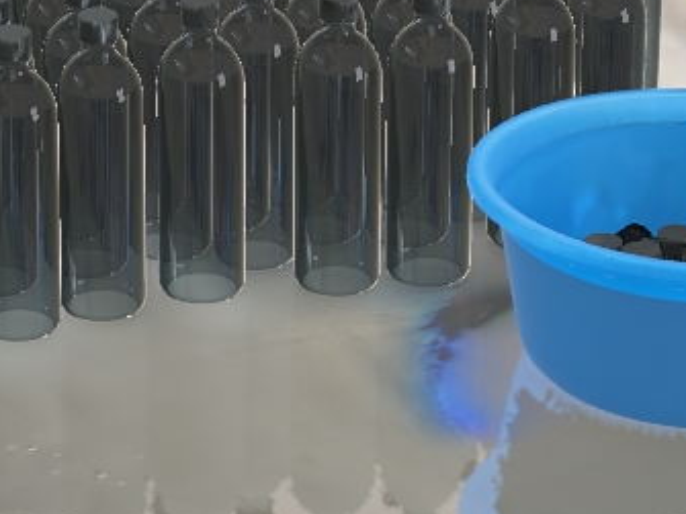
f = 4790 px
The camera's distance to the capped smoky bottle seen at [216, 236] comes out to 3.42 m.
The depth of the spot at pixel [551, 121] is 3.43 m.
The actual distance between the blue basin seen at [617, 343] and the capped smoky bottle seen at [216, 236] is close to 0.34 m.
